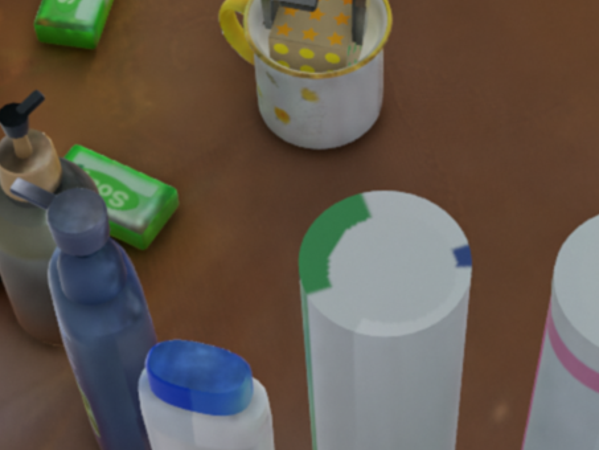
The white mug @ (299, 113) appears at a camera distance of 1085 mm.
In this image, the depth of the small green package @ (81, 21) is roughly 1164 mm.
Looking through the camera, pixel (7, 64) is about 1173 mm away.
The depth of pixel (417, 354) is 606 mm.
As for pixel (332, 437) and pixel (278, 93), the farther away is pixel (278, 93).
